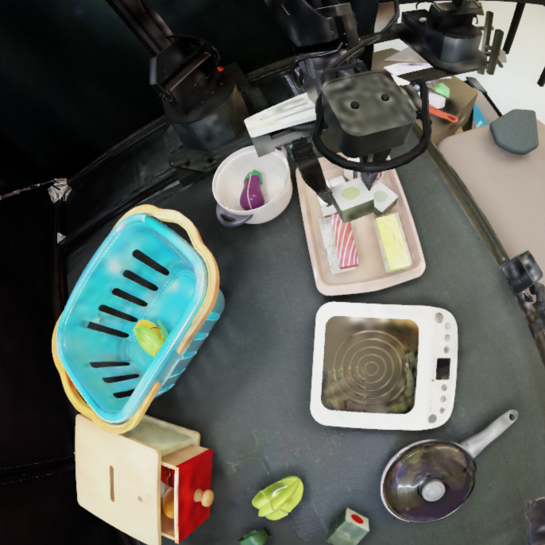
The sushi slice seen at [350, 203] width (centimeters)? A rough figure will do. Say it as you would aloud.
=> four centimetres
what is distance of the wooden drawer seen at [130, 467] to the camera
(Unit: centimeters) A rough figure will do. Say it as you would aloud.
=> twenty-seven centimetres
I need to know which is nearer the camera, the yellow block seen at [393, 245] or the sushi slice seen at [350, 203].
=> the sushi slice
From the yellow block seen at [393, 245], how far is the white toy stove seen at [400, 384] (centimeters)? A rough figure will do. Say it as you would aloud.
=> seventeen centimetres
